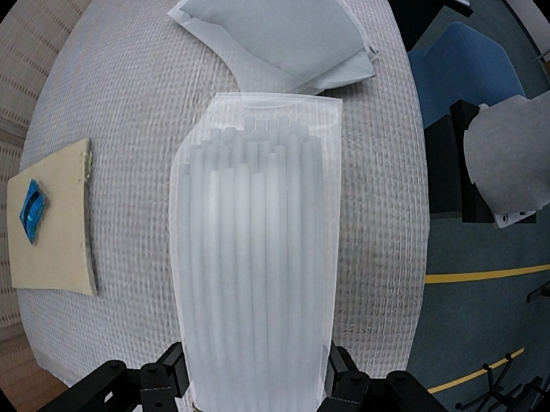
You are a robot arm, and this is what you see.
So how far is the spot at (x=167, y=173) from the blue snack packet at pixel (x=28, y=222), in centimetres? Just about 27 cm.
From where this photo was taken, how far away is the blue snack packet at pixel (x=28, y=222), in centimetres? 20 cm, roughly.
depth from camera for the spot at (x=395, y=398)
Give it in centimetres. Maybe 6 cm.
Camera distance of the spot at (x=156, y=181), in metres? Approximately 0.23 m.
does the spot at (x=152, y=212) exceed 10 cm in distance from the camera Yes
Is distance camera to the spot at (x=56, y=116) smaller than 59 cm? Yes
